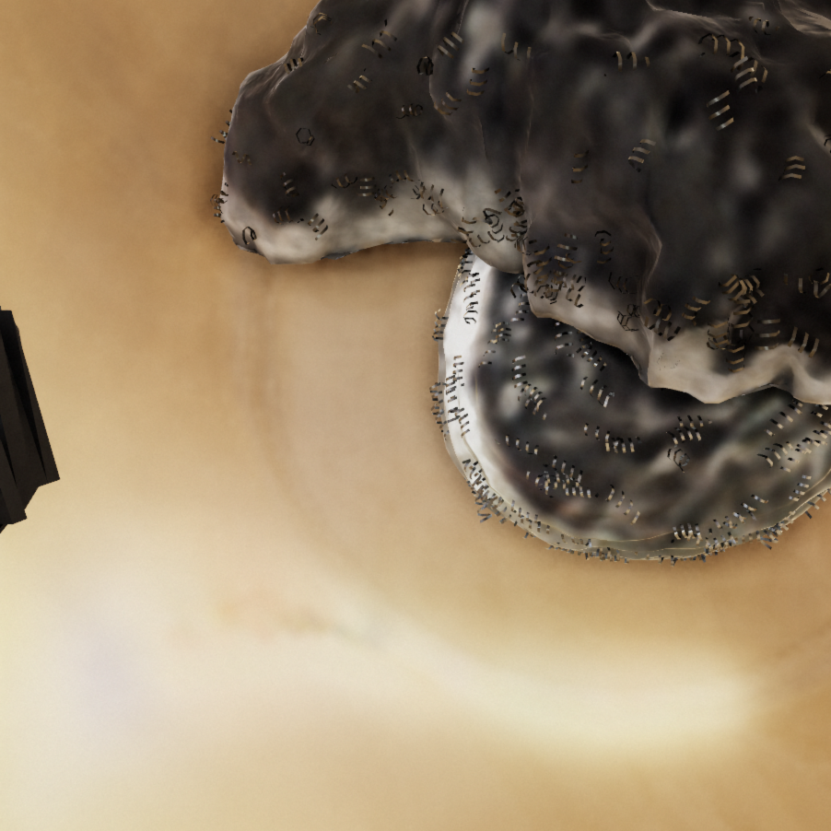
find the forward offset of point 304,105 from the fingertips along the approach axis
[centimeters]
7.6
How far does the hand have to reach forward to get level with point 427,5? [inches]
2.7
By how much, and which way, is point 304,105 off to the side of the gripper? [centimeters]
left by 3.6
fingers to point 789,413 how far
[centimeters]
7.7
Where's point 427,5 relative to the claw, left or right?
left
